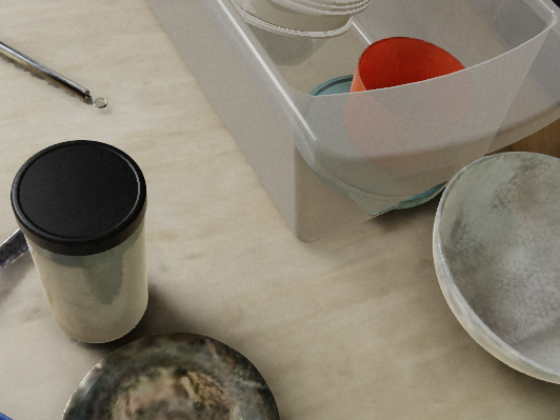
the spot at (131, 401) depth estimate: 11.2 inches
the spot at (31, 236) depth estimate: 8.9 inches
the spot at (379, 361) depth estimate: 12.9 inches
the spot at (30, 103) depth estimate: 15.2 inches
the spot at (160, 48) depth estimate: 17.0 inches
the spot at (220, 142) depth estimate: 15.5 inches
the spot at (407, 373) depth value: 12.9 inches
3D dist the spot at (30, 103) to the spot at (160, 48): 3.8 inches
